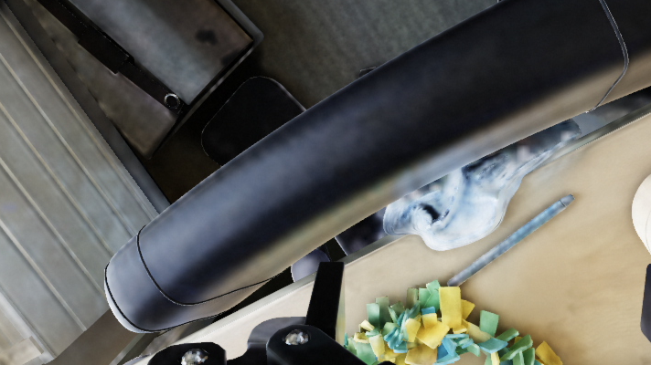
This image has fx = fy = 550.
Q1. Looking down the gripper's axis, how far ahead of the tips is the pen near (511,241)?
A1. Approximately 12.3 in.

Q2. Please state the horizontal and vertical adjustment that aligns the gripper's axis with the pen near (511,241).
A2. You'd move 3.5 in right and 4.6 in down.

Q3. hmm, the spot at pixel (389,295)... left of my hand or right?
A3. Left, no doubt.

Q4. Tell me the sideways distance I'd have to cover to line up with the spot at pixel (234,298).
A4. Should be 6.2 in left.

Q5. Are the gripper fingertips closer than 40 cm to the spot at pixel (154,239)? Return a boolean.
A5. true

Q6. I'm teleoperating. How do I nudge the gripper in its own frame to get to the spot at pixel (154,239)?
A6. Shift 7.5 in left, 2.8 in down and 8.2 in forward.

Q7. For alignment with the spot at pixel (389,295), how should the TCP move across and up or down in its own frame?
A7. It's 0.9 in left and 7.3 in down.

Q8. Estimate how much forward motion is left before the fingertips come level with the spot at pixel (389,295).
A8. 13.7 in forward.

